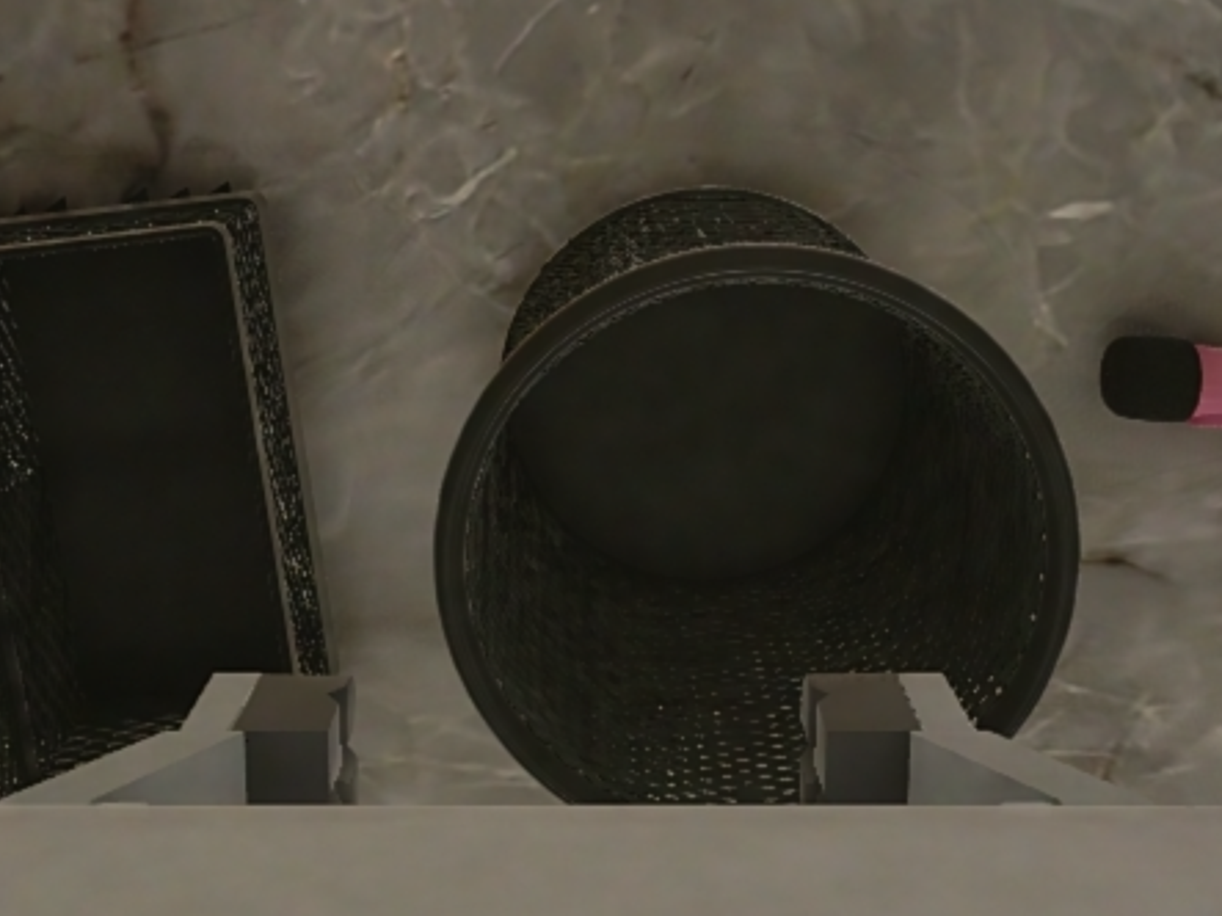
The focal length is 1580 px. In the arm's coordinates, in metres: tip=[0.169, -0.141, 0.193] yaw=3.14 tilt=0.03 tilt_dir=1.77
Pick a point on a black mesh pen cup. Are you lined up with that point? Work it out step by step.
Black mesh pen cup: at (729, 395)
Going straight down, the gripper lands at: (581, 404)
Gap right in the image: about 0.029 m
Gap up in the image: about 0.001 m
Image right, in the arm's axes = (cos(yaw), sin(yaw)) = (cos(3.14), sin(3.14)) = (-1.000, 0.002)
Image up, in the arm's axes = (-sin(yaw), cos(yaw)) = (-0.002, -1.000)
Move = gap right * image right + gap up * image up = 0.029 * (-1.000, 0.002) + 0.001 * (-0.002, -1.000) = (-0.029, -0.001) m
Target = tip + move = (0.169, -0.141) + (-0.029, -0.001) = (0.140, -0.142) m
Length of the move = sqrt((-0.029)^2 + (-0.001)^2) = 0.029 m
Lined up (within 0.02 m)? 0.029 >= 0.02, so no
